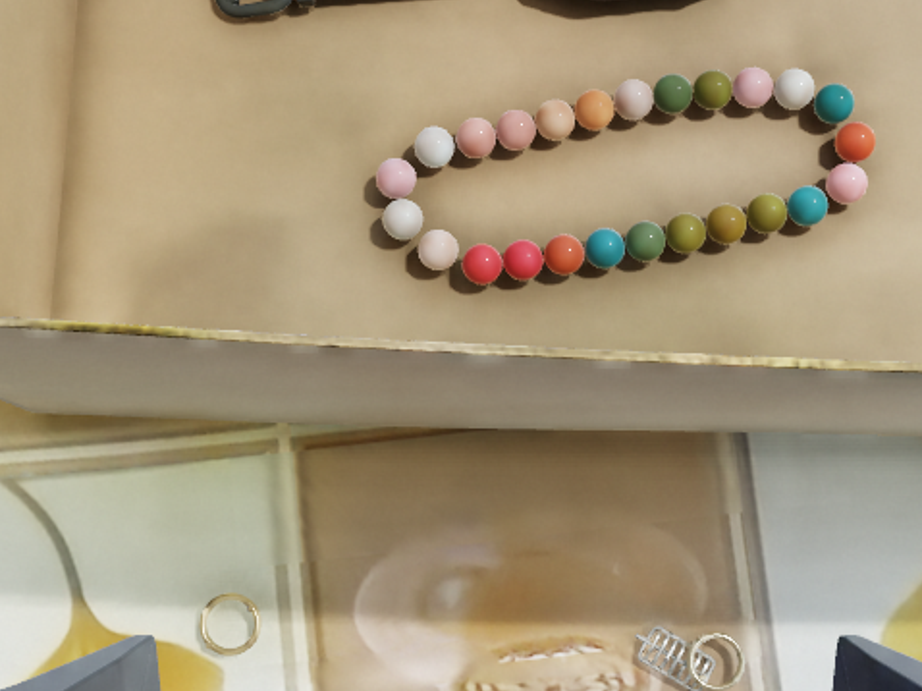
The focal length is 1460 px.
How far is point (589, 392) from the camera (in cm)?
26.4
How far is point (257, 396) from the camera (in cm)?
29.3
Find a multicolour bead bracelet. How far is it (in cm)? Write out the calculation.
Location: (523, 132)
Endpoints: (457, 133), (811, 79)
Size in pixels = sqrt((811 - 457)**2 + (133 - 79)**2) = 358 px
True size ~ 8.3 cm
Distance = focal length * true size / size in pixels = 1460 * 8.3 / 358 = 33.8 cm
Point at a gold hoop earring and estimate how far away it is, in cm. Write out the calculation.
Location: (257, 620)
Endpoints: (202, 610), (258, 638)
Size in pixels = sqrt((258 - 202)**2 + (638 - 610)**2) = 63 px
True size ~ 1.4 cm
Distance = focal length * true size / size in pixels = 1460 * 1.4 / 63 = 32.4 cm
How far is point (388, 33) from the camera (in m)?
0.350
